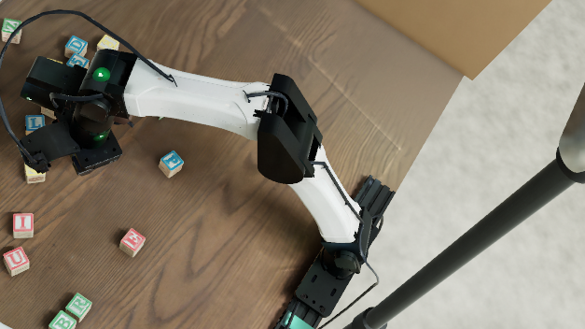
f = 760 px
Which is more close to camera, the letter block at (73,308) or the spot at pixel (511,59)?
The letter block at (73,308)
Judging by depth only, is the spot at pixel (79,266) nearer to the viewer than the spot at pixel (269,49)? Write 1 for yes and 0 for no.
1
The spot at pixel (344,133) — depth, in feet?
4.9 ft
